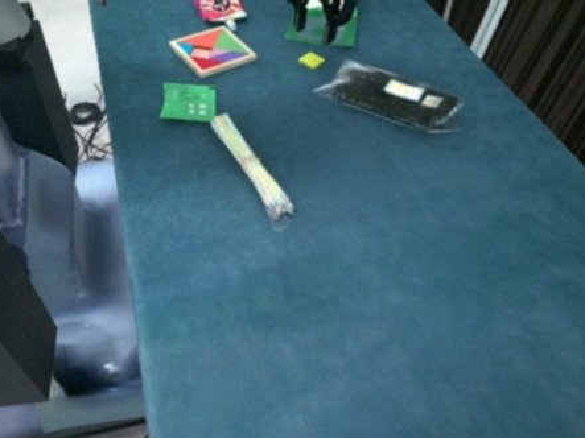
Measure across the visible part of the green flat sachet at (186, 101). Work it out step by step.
Actual span ≈ 8.1 cm
Edge pixels: (165, 100), (215, 104)
Apparent span = √((215 - 165)² + (104 - 100)²) = 50 px
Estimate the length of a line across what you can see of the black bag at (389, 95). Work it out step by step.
Actual span ≈ 21.2 cm
Edge pixels: (334, 79), (455, 116)
Apparent span = √((455 - 334)² + (116 - 79)²) = 127 px
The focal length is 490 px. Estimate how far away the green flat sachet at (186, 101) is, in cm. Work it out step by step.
Depth = focal length · actual span / apparent span = 490 · 8.1 / 50 = 79.4 cm
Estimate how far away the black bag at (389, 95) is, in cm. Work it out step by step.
Depth = focal length · actual span / apparent span = 490 · 21.2 / 127 = 81.8 cm
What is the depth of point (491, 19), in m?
1.184
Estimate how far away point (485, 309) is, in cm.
59.7
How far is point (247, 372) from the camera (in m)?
0.534
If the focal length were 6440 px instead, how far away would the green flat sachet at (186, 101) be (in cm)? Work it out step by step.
Depth = focal length · actual span / apparent span = 6440 · 8.1 / 50 = 1043.3 cm
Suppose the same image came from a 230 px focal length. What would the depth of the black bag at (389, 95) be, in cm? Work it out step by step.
Depth = focal length · actual span / apparent span = 230 · 21.2 / 127 = 38.4 cm
